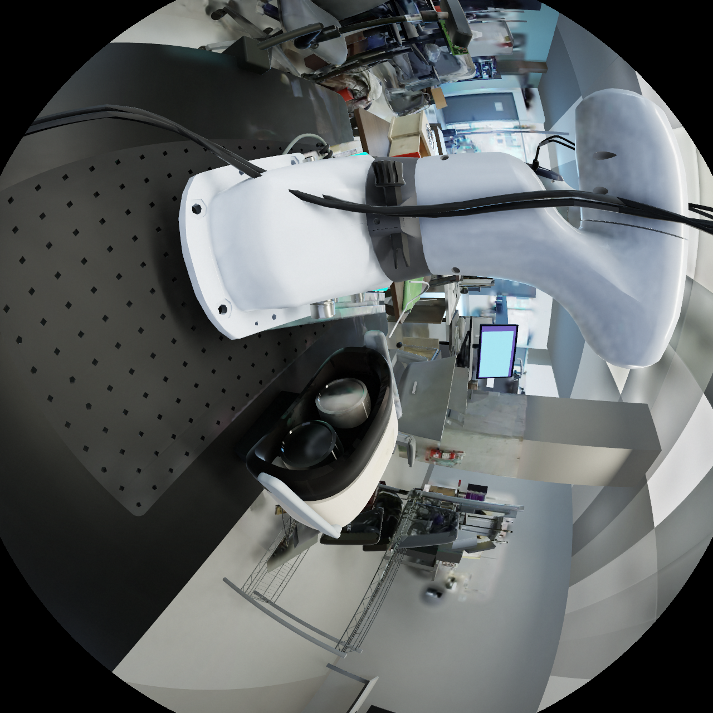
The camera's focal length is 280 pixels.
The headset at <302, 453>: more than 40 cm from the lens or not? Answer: Nope
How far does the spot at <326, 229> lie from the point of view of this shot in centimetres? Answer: The spot at <326, 229> lies at roughly 17.1 cm from the camera.
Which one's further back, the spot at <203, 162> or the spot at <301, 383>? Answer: Given the spot at <203, 162> and the spot at <301, 383>, the farther one from the lens is the spot at <301, 383>.
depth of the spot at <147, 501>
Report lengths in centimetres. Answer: Seen from the camera, the spot at <147, 501> lies at a depth of 18.1 cm.
